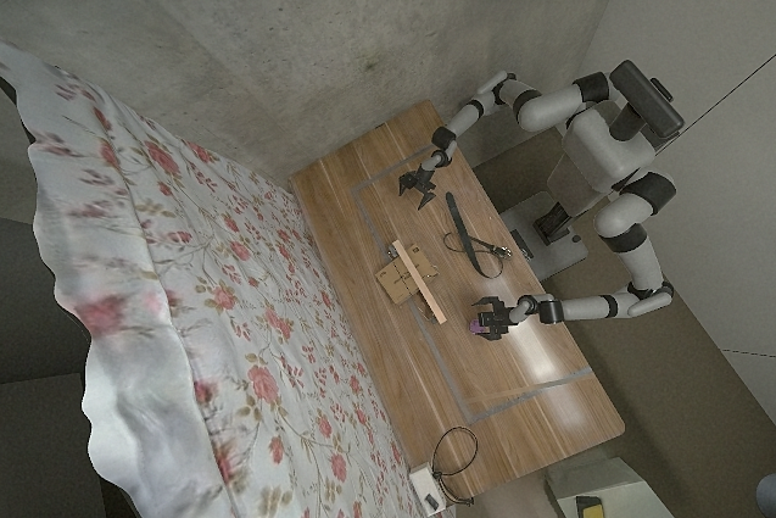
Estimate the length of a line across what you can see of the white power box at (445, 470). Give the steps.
Actual size: about 21.3 cm
Opposite edges: (410, 479), (470, 465)
Size in pixels = sqrt((470 - 410)^2 + (479 - 465)^2) = 62 px
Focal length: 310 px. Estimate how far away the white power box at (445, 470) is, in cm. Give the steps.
Distance = focal length * actual size / size in pixels = 310 * 21.3 / 62 = 106.5 cm
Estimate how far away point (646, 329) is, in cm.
180.8
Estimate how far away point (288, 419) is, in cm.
65.1
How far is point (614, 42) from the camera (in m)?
1.375
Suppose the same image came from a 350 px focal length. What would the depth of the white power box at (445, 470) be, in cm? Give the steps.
Distance = focal length * actual size / size in pixels = 350 * 21.3 / 62 = 120.2 cm
